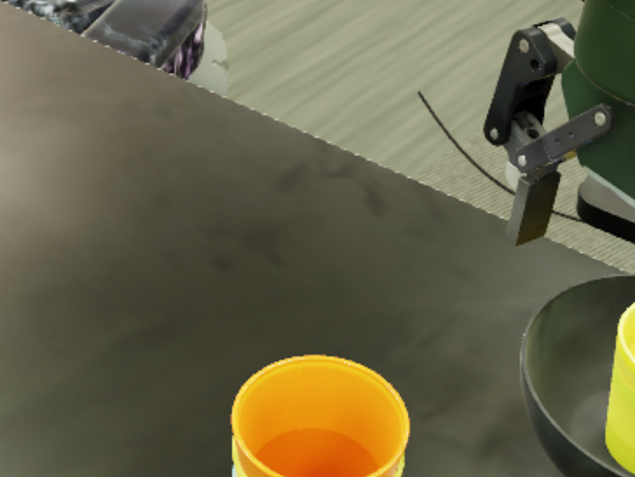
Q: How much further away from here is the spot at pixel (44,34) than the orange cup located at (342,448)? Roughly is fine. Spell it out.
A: forty-five centimetres
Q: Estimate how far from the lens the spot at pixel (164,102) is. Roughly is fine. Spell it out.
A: ninety centimetres
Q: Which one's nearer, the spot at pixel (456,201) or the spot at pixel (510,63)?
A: the spot at pixel (510,63)
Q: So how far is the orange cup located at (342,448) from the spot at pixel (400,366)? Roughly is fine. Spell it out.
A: sixteen centimetres
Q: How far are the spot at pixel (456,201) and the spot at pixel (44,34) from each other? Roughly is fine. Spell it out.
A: forty-one centimetres
